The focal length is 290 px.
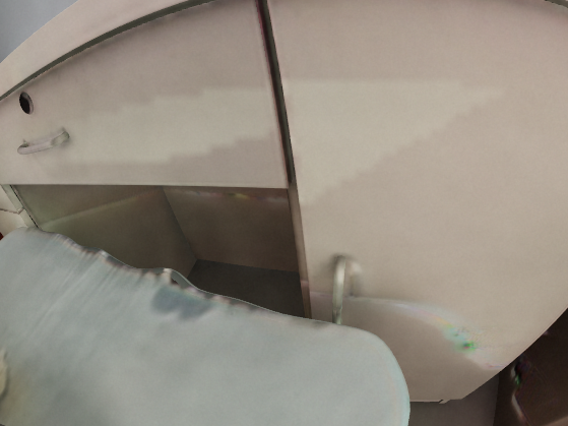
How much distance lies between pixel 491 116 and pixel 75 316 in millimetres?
378

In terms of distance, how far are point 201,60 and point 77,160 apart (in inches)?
6.76

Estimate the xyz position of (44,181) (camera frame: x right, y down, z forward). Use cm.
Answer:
(-28.6, -3.6, 26.2)

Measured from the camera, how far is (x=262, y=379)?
18.1cm

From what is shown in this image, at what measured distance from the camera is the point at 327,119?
0.487 ft

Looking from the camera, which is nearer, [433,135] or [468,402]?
[433,135]

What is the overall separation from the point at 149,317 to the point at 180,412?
0.311ft

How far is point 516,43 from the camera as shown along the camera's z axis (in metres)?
0.092

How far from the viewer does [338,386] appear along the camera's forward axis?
0.559ft

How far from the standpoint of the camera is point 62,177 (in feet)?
0.802

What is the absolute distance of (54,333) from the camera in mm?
215

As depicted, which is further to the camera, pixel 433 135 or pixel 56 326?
pixel 56 326

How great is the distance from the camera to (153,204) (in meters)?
0.723

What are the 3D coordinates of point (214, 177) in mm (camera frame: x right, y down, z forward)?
(-47, -24, 194)

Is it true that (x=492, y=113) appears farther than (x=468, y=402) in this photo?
No

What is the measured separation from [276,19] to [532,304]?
321 mm

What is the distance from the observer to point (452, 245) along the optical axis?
183 mm
